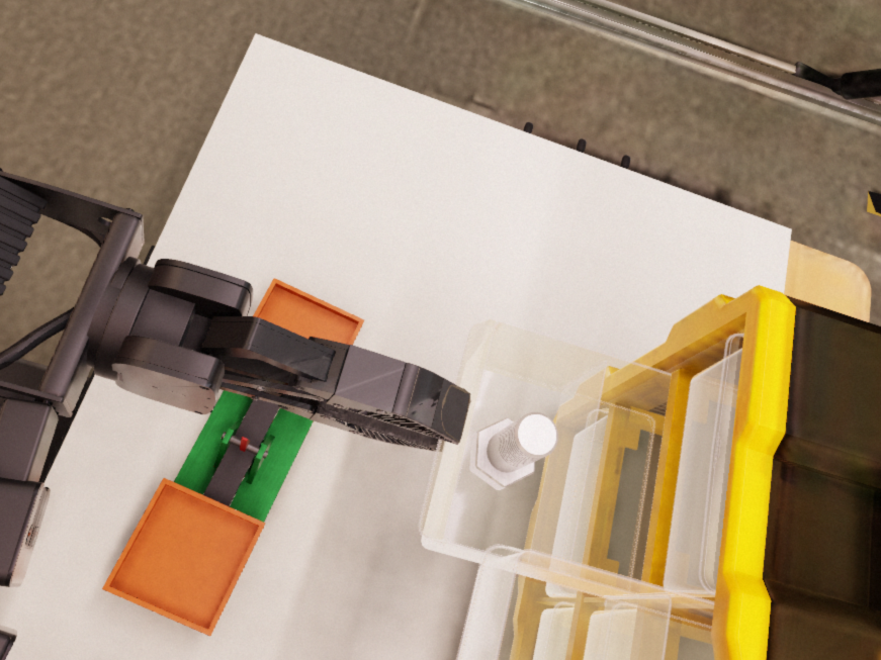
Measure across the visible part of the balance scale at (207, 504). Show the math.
Physical size ≈ 7.0 cm
Edge pixels: (160, 482), (261, 531)
Size in pixels = √((261 − 160)² + (531 − 482)²) = 112 px
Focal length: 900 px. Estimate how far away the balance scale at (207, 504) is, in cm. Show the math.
Depth = focal length × physical size ÷ size in pixels = 900 × 7.0 ÷ 112 = 56.2 cm
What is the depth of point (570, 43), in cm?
160.0
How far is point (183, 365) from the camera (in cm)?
39.9
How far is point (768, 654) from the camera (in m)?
0.34
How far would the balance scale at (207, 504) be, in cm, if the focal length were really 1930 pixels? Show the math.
Depth = focal length × physical size ÷ size in pixels = 1930 × 7.0 ÷ 112 = 120.6 cm
